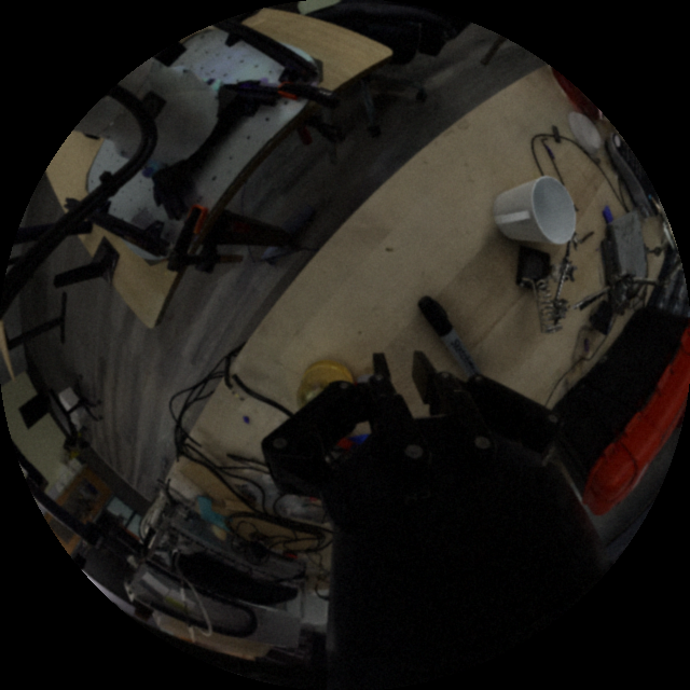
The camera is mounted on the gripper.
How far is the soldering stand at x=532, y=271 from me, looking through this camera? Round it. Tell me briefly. Depth: 9 inches.
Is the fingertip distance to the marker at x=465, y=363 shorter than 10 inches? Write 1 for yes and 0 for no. 1
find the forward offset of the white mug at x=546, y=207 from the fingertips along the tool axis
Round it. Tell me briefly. 3 inches ahead.
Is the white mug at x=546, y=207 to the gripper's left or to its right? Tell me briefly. Should be right.
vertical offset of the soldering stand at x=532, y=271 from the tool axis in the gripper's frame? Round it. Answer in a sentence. Shift 3 inches up.
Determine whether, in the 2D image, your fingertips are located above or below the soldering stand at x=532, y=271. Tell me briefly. In the 2D image, the fingertips are below the soldering stand at x=532, y=271.
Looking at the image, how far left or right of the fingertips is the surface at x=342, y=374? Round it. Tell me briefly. Best guess: 2 inches left.
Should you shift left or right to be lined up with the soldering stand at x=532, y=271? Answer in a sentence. For the soldering stand at x=532, y=271, it's right.
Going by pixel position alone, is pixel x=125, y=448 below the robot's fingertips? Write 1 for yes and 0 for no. 1.
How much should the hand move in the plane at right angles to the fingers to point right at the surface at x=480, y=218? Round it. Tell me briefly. Roughly 5 inches right and 5 inches up.
